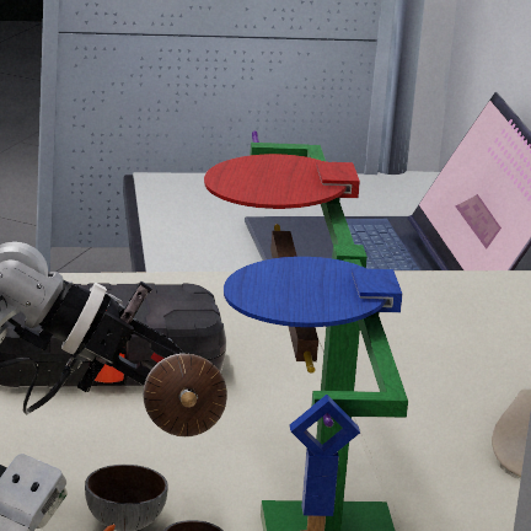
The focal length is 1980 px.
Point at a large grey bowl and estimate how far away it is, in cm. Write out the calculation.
Position in the image: (133, 509)
Endpoints: (84, 497), (167, 497)
Size in pixels = 167 - 84 = 83 px
Physical size ≈ 7.5 cm
Depth = focal length * physical size / size in pixels = 1980 * 7.5 / 83 = 178.9 cm
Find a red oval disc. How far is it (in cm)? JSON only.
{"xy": [229, 184], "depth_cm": 177.5}
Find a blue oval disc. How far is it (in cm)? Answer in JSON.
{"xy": [327, 284], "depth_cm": 157.5}
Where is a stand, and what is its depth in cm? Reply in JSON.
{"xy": [344, 358], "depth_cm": 171.9}
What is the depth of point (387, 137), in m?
3.181
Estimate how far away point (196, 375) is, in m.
1.641
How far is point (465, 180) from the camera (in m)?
2.887
